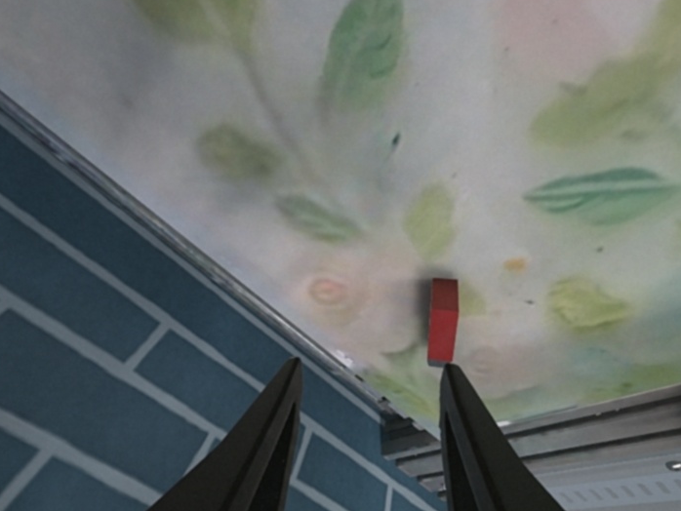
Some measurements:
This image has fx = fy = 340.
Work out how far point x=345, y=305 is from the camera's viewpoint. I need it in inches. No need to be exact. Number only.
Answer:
8
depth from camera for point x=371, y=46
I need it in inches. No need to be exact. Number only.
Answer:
4
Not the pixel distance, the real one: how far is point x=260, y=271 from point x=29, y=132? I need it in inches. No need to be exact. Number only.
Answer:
7
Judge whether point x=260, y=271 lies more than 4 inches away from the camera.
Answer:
Yes
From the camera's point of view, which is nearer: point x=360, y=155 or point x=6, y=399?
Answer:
point x=360, y=155
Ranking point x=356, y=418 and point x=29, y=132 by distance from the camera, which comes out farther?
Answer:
point x=356, y=418
